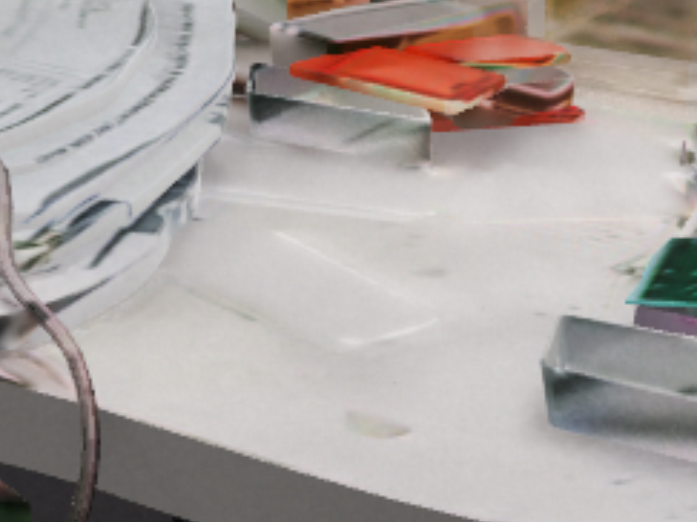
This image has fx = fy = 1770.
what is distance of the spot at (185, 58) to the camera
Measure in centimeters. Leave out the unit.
58
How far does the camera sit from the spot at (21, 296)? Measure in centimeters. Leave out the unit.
46
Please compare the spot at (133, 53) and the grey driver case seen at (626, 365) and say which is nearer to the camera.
grey driver case seen at (626, 365)
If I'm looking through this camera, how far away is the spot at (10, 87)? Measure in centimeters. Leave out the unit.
53
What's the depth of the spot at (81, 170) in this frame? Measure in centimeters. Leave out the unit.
50
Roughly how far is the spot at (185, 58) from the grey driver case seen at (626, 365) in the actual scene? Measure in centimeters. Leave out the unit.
20
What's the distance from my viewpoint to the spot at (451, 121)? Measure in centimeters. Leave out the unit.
60
